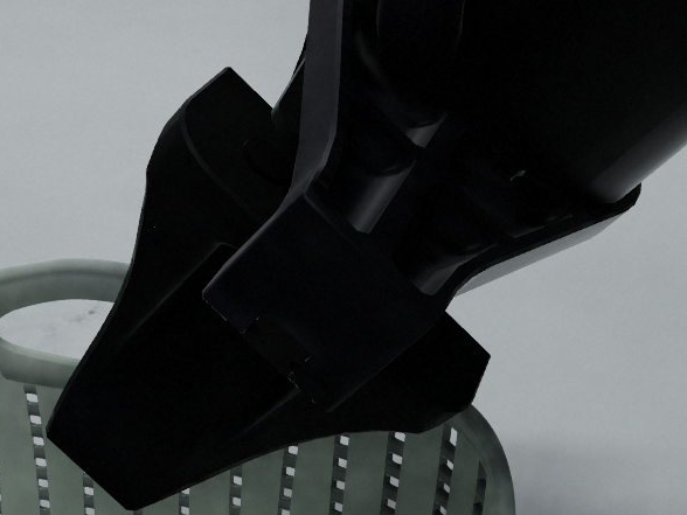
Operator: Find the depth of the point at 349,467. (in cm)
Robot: 24 cm
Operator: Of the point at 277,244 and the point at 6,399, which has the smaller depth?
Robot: The point at 277,244
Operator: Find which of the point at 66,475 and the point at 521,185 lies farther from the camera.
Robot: The point at 66,475
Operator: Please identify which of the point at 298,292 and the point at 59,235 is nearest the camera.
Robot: The point at 298,292
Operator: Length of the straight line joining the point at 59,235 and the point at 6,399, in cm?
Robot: 21 cm
